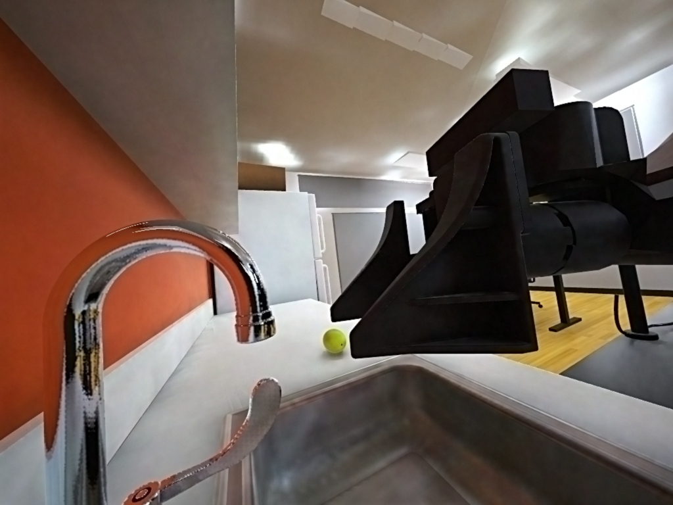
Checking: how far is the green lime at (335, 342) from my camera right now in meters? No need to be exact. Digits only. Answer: 0.51
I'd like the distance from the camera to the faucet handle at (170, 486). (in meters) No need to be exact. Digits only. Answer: 0.16
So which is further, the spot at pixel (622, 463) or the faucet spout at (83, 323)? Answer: spot at pixel (622, 463)
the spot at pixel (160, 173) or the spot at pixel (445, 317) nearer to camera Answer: spot at pixel (445, 317)
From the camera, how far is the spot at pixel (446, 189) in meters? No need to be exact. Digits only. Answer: 0.15
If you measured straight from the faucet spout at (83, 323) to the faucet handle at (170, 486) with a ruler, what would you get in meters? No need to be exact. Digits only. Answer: 0.14
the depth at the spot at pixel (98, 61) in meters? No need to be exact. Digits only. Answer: 0.26
